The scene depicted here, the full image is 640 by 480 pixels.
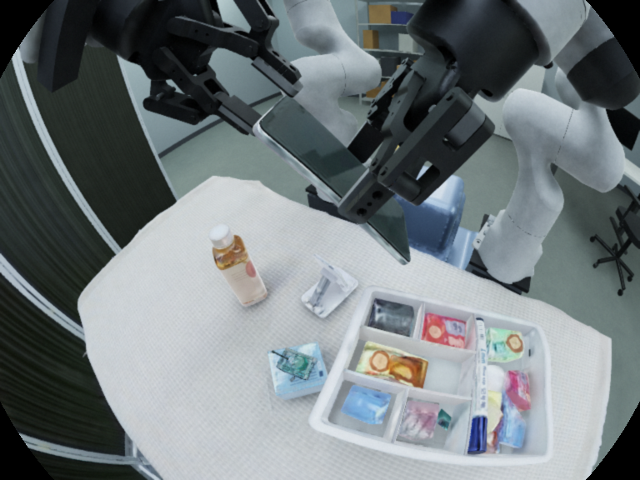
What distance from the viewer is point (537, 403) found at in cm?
12.9

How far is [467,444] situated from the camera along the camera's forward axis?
11.5cm

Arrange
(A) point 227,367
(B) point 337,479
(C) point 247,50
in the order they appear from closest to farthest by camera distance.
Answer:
(C) point 247,50 < (B) point 337,479 < (A) point 227,367

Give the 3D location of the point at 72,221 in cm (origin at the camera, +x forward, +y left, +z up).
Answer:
(74.9, 117.2, 8.9)

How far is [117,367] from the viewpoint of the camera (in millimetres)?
380

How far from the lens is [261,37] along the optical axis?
0.116m

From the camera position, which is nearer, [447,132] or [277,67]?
[447,132]

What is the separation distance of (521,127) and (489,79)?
1.094 ft

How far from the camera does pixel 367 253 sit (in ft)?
1.810

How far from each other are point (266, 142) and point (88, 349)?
730 millimetres

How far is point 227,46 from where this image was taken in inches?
4.57

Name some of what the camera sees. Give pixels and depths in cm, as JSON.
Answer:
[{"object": "white marker", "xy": [480, 392], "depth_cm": 14.8}, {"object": "white phone stand", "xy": [335, 290], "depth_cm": 48.4}, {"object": "drink bottle", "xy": [231, 260], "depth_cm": 38.3}, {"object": "black phone", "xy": [302, 131], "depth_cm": 16.3}]

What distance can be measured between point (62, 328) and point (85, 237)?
0.481 metres

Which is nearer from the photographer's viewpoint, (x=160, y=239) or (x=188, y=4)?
(x=188, y=4)

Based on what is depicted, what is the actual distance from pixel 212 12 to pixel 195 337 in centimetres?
52.0

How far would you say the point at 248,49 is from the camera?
11.7cm

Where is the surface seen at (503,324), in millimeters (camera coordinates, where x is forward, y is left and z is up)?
(206, -200, -92)

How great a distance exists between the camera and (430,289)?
46.9 centimetres
